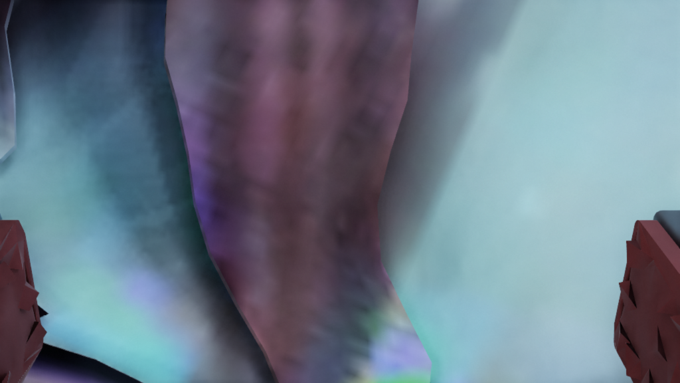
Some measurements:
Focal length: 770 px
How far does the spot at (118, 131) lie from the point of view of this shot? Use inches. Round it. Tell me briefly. From the viewpoint of this photo, the spot at (118, 131) is 5 inches away.
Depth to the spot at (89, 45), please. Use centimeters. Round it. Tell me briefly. The z-distance from the camera to the spot at (89, 45) is 14 centimeters.
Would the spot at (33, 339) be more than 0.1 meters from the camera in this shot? No.
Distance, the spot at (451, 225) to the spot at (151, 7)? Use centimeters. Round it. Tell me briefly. The spot at (451, 225) and the spot at (151, 7) sit about 7 centimeters from each other.
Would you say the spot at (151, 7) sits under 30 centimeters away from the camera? Yes.
